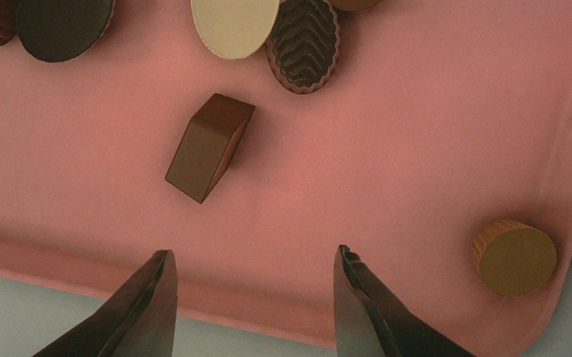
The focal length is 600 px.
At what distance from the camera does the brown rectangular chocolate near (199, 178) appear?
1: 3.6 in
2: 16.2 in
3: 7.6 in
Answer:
3
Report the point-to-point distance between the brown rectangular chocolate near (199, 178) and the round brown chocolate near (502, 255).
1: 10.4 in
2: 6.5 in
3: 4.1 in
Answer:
3
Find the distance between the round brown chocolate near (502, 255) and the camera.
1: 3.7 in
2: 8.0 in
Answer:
2
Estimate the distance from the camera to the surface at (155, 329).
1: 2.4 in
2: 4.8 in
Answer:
2
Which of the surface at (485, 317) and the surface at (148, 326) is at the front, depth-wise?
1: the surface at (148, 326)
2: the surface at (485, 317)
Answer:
1
